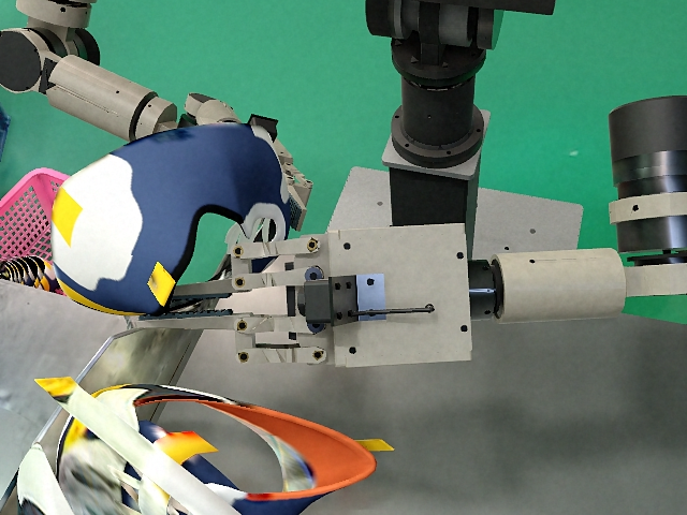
Q: How far away does pixel <436, 302> sit from the point where this was shot?
(A) 11 cm
(B) 18 cm
(C) 44 cm
(D) 28 cm
A: (C) 44 cm
Q: What's the camera's distance to the pink plastic basket at <44, 189>?
(A) 198 cm
(B) 80 cm
(C) 126 cm
A: (A) 198 cm
Q: Is it the case that the orange lined shoe at <98, 468> is closer to the camera than pixel <536, 312>?
(A) Yes
(B) No
A: (B) No
Q: What is the distance between the pink plastic basket at <44, 189> and the orange lined shoe at <98, 468>, measured point to point?
(A) 277 cm
(B) 151 cm
A: (B) 151 cm
Q: Pixel <32, 174> is how far from the camera?
(A) 665 cm
(B) 1230 cm
(C) 359 cm
(D) 194 cm
A: (D) 194 cm
Q: Distance of pixel <265, 179> from the lens?
(A) 53 cm
(B) 14 cm
(C) 27 cm
(D) 7 cm
A: (A) 53 cm
Q: depth of pixel <536, 12>
(A) 77 cm
(B) 125 cm
A: (A) 77 cm
Q: Distance from pixel <536, 12> to pixel <384, 9>?
(A) 19 cm
(B) 10 cm
A: (A) 19 cm
